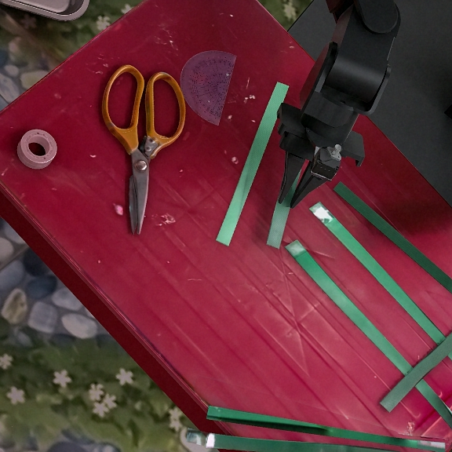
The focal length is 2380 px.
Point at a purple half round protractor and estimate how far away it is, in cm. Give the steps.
Position in the image: (206, 80)
Endpoints: (180, 78), (227, 90)
Size in the image = sqrt((227 - 180)**2 + (90 - 78)**2) = 49 px
Actual size ~ 5.8 cm
Depth = focal length * actual size / size in the image = 2380 * 5.8 / 49 = 281.7 cm
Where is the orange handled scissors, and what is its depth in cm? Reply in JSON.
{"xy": [139, 164], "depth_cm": 269.0}
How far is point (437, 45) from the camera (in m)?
3.227
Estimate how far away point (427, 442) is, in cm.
269.1
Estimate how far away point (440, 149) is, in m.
3.160
